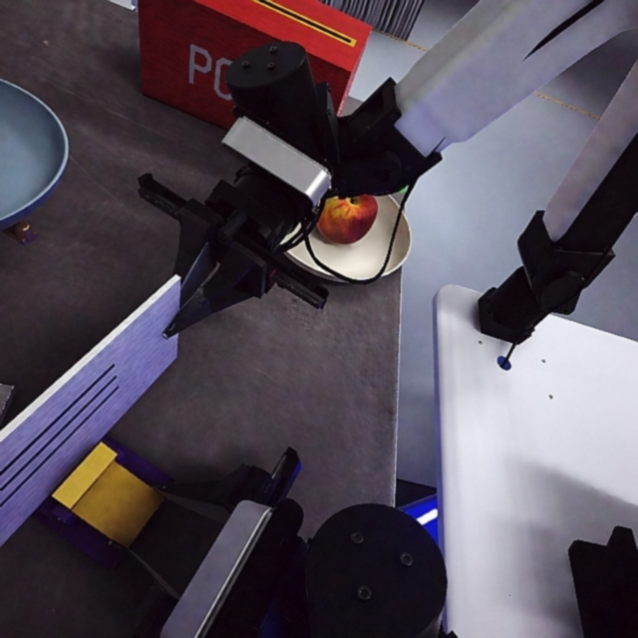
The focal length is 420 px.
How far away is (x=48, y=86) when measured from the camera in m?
0.539

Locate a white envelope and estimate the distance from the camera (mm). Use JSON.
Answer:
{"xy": [48, 431], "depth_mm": 225}

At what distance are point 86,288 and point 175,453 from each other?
0.185 meters

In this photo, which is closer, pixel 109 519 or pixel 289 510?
pixel 289 510

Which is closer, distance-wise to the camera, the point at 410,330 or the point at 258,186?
the point at 258,186

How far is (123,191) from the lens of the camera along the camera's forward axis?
1.581ft

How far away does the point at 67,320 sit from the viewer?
0.383 m

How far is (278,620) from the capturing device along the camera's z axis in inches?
8.03

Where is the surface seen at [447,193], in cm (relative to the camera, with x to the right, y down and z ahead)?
(61.7, -60.3, 201.8)

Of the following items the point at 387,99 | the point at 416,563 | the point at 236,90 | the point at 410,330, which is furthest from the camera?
the point at 410,330

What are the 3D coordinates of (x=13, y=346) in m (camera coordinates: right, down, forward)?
(-0.261, 0.023, 0.358)

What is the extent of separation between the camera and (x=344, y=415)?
1.355 ft

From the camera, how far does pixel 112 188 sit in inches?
18.88

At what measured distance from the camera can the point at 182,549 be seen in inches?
12.43

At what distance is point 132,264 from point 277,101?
24.1cm

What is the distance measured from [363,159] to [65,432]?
27.2 centimetres

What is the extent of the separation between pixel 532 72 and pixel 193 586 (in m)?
0.353

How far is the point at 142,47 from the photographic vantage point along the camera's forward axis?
1.740ft
